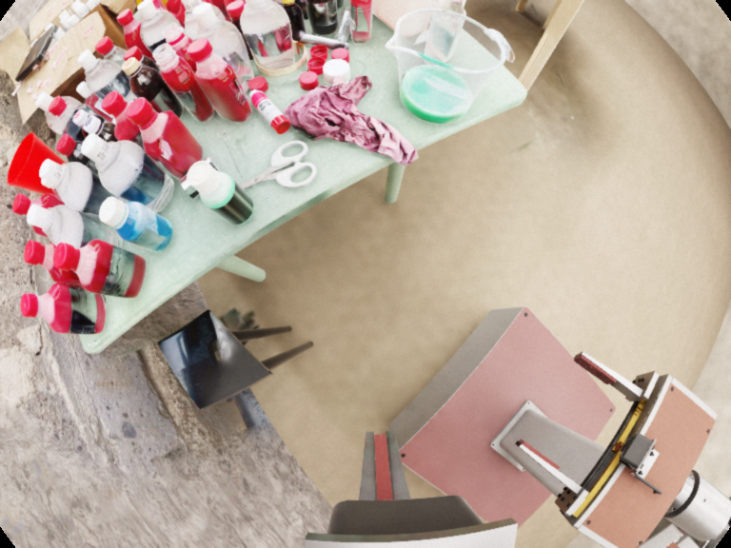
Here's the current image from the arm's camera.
What is the depth value of the pink rag at x=307, y=111? Report lengths in mm. Just the number.
376

Say which is more distant from the camera: the red bottle at x=176, y=144 or the black stool at x=222, y=358.
black stool

Estimate the camera's range to the surface at x=195, y=198. Report lengths in mm. Just the number.
398

What's the distance to the surface at x=412, y=352 from the camera position? Report lengths in mm. Just the number.
1089

